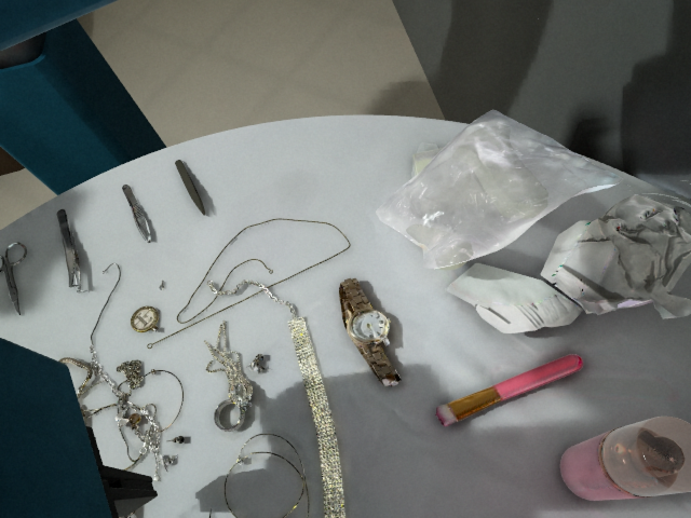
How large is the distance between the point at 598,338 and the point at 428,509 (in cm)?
18.3

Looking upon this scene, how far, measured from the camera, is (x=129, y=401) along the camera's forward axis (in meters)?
0.390

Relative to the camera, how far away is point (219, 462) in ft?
1.179

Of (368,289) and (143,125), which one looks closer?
(368,289)

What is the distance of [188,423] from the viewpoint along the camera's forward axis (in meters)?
0.377

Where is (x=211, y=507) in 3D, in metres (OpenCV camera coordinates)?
(-0.099, 0.183, 0.345)

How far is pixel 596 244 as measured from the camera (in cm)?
34.2

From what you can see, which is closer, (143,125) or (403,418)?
(403,418)

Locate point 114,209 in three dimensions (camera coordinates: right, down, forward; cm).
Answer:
(-24.3, -5.2, 49.3)

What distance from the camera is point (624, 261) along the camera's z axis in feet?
1.087

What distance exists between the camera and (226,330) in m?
0.410

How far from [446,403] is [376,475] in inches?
2.92

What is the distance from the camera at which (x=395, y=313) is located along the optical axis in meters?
0.396

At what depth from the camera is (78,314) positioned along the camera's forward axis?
1.440 feet

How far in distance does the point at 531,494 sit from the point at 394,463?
0.095 meters

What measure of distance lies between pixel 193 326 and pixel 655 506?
37.1 centimetres
